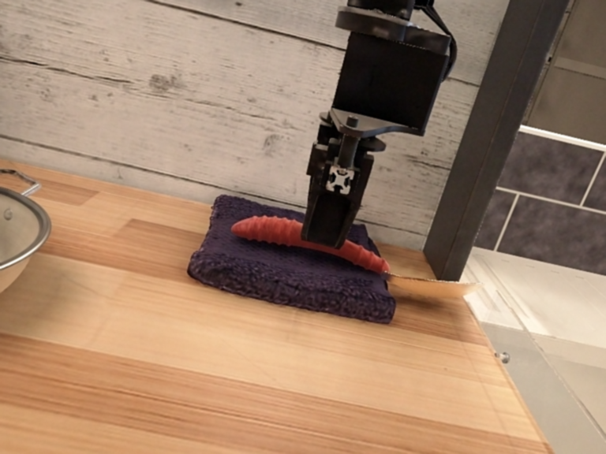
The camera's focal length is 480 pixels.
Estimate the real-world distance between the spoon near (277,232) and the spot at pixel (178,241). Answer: 59 millimetres.
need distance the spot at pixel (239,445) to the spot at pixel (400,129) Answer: 149 millimetres.
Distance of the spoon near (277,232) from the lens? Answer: 252 millimetres.
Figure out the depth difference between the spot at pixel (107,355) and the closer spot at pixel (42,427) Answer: 34 millimetres.
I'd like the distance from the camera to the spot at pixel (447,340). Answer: 236 millimetres.
